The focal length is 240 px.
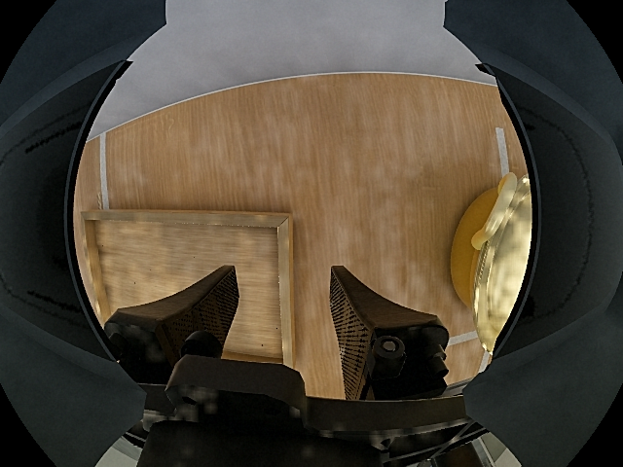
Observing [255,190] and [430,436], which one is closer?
[430,436]

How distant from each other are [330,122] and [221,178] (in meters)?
0.106

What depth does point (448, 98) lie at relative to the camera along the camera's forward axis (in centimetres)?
17.3

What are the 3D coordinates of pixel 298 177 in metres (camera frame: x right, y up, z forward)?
(-0.011, 0.046, 0.194)

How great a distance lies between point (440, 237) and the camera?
0.645 feet

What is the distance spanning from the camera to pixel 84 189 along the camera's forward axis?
0.205 m

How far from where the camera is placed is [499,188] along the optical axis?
12.8 centimetres

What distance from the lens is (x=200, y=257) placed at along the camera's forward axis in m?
0.202

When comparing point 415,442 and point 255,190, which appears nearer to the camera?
point 415,442

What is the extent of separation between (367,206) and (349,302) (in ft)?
0.421

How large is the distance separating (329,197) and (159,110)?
7.73 inches

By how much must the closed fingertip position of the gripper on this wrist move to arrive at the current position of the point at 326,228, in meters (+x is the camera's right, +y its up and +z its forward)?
(0.028, 0.029, 0.077)

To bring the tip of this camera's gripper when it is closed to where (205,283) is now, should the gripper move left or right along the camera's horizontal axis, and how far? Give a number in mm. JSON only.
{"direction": "left", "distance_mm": 29}

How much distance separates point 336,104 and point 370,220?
104 millimetres

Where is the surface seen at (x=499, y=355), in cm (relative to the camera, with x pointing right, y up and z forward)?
(1.2, -0.8, 1.1)

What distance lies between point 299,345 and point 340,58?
264 millimetres

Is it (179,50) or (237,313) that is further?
(237,313)

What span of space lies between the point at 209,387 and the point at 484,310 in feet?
0.586

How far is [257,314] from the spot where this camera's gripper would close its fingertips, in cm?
10.6

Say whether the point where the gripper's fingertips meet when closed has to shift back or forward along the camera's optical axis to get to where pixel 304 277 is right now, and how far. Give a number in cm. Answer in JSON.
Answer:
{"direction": "forward", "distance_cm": 8.6}

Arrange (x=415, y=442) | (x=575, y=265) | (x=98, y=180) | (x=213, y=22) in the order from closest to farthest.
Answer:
(x=575, y=265)
(x=415, y=442)
(x=213, y=22)
(x=98, y=180)

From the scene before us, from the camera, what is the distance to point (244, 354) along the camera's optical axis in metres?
0.218

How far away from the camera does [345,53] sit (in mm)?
145

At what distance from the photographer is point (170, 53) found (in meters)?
0.107

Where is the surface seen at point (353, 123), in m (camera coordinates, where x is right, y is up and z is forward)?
(0.036, 0.093, 0.183)

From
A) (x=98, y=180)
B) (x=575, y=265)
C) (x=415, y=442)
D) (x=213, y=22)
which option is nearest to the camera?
(x=575, y=265)

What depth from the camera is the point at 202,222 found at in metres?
0.178
